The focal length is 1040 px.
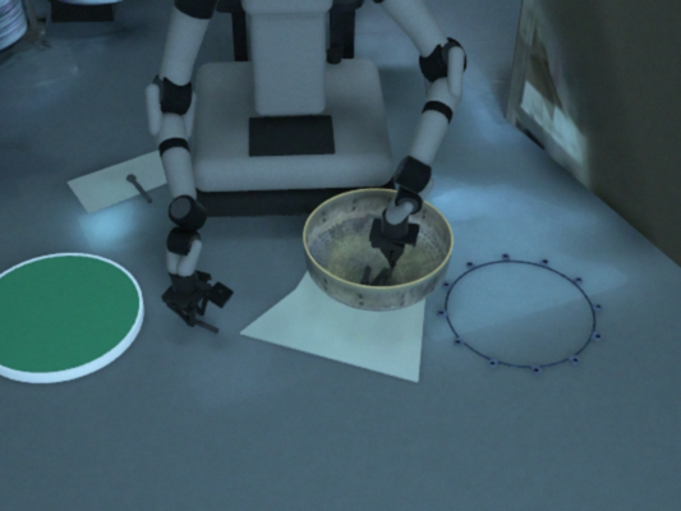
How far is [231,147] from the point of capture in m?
2.412

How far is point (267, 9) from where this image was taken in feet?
7.360

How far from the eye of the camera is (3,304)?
2285 mm

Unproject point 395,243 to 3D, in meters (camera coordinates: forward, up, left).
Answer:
(2.247, 0.026, -0.119)

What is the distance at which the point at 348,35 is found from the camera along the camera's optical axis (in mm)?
2946

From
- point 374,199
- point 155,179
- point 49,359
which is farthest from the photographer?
point 155,179

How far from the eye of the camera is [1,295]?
2306mm

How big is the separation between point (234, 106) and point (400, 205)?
594 mm

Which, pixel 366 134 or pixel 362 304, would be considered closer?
pixel 362 304

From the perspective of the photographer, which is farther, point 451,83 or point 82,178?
point 82,178

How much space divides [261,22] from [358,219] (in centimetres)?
50.1

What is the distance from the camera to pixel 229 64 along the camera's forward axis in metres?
2.676

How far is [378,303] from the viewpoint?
2.188m

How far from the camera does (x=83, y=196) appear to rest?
2.593 metres

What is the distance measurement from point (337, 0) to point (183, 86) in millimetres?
570

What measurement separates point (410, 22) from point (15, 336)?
1071mm

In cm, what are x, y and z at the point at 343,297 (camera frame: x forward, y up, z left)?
(220.2, -8.8, -0.5)
